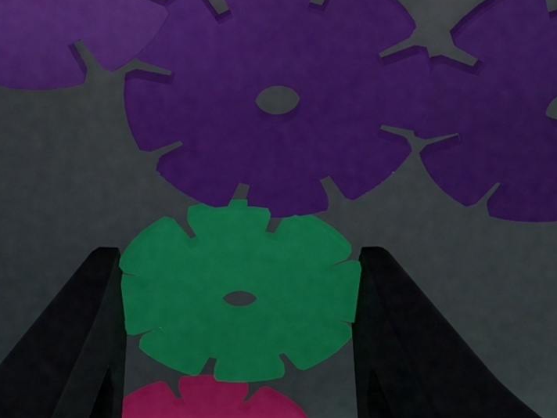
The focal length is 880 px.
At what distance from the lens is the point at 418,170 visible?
0.103 m

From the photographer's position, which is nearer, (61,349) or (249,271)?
(61,349)

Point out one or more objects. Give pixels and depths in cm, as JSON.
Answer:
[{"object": "green snowflake block", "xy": [210, 263], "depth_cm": 10.9}]

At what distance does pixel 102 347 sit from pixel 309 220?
0.093ft

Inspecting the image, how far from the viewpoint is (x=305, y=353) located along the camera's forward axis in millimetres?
120

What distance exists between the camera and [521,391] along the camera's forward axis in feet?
0.430

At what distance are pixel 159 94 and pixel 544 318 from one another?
0.062 metres

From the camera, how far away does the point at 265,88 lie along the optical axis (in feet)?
0.302

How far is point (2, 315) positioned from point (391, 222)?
0.053 metres

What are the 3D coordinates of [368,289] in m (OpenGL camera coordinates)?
(0.011, -0.009, -0.104)

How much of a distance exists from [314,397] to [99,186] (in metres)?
0.049

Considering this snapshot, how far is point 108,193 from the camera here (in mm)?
104

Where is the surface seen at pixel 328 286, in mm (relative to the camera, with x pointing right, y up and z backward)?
(6, -10, -112)

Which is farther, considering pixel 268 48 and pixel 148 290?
pixel 148 290

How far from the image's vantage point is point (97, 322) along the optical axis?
0.092 m

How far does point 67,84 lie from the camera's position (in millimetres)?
91

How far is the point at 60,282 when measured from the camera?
11.3cm
